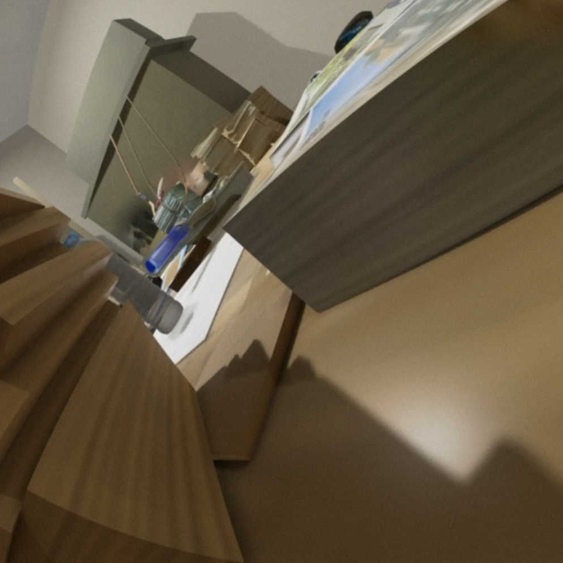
closest between the flat board at column 240, row 397 and the surface at column 10, row 424: The surface at column 10, row 424.
shallower of the surface at column 535, row 384 and the surface at column 225, row 319: The surface at column 535, row 384.
distance camera to the surface at column 87, row 508: 6.3 centimetres.
